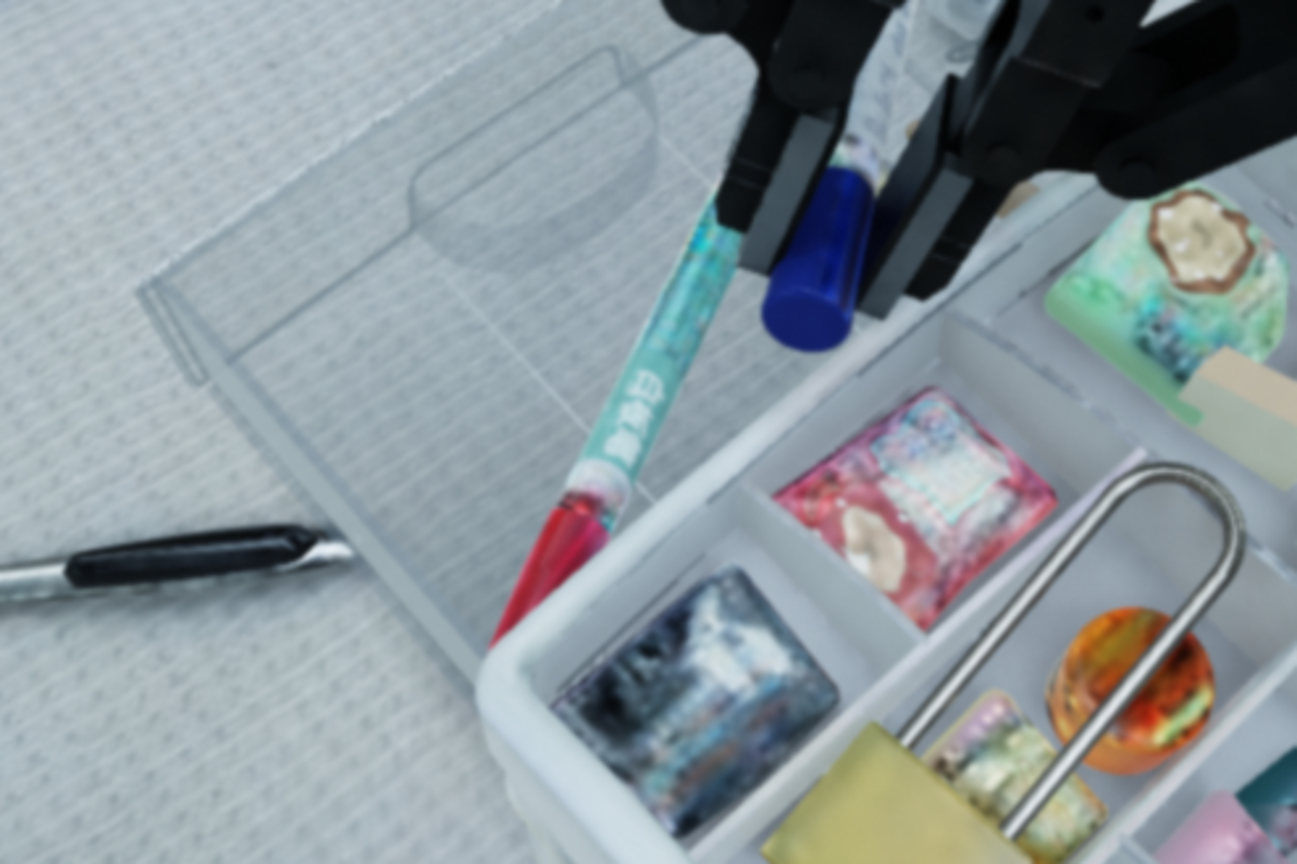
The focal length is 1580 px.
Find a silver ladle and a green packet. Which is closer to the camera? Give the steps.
Silver ladle: at (248, 565), depth ≈ 49.5 cm
Green packet: at (1227, 284), depth ≈ 33.4 cm
Compare the depths: 33.4 < 49.5
Closer: green packet
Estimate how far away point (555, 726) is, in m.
0.273
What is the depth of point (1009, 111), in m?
0.222
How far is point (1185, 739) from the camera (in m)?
0.286
